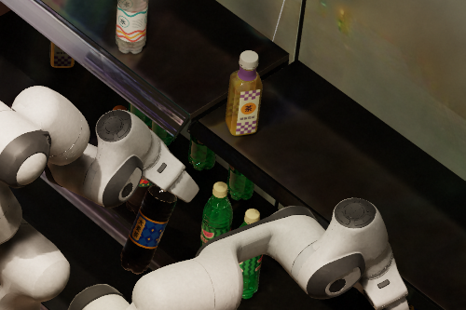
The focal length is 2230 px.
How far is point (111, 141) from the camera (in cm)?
413.9
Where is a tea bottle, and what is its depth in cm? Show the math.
Position in the image: (239, 96)
Opposite edges: (228, 91), (261, 95)
Span in pixels = √((261 - 228)² + (95 - 91)²) = 33 px
Real span ≈ 6.7 cm
Depth = focal length · real span / span in pixels = 2230 · 6.7 / 33 = 452.8 cm
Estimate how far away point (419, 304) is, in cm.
409.6
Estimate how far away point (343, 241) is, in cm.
372.1
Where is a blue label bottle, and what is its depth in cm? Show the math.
Position in the image: (146, 236)
Opposite edges: (133, 224), (162, 236)
Span in pixels = √((162 - 133)² + (236 - 224)²) = 31 px
Real span ≈ 6.2 cm
Depth = focal length · real span / span in pixels = 2230 · 6.2 / 31 = 446.0 cm
